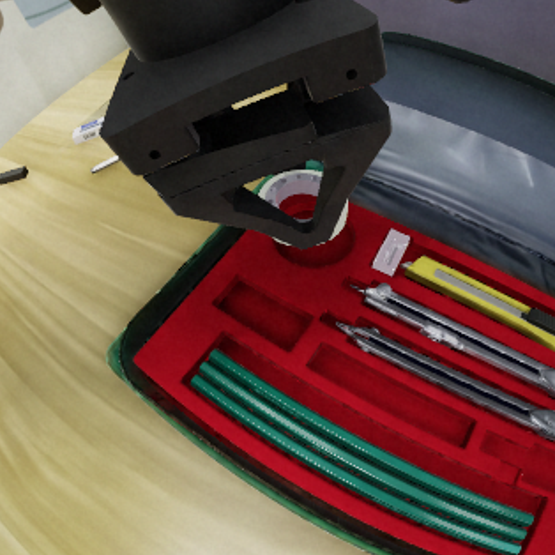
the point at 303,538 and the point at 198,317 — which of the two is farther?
the point at 198,317

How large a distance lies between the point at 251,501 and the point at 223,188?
0.450 feet

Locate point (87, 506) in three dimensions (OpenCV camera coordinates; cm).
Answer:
(-9.2, 12.2, 13.4)

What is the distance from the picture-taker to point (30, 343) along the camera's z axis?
0.183 meters

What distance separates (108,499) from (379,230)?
0.207 m

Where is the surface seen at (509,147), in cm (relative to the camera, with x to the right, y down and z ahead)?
(17.8, -9.0, 20.8)

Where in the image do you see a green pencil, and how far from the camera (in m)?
[412,474], 0.126 m

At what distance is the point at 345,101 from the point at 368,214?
0.120 metres

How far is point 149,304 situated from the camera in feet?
0.582

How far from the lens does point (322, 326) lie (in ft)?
0.544

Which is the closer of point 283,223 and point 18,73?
point 283,223

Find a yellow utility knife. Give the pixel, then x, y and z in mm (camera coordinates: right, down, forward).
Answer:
(548,329), at (148, 34, 150)

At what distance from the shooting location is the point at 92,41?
370 millimetres

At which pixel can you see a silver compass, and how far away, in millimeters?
[518,368], 143 millimeters

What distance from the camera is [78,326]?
189 millimetres

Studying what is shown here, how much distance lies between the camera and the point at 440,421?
14.3cm

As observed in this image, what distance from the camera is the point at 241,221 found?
0.115 metres

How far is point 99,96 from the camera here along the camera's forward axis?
347 millimetres

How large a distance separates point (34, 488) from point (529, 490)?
0.247m

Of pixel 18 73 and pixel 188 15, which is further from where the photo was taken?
pixel 18 73
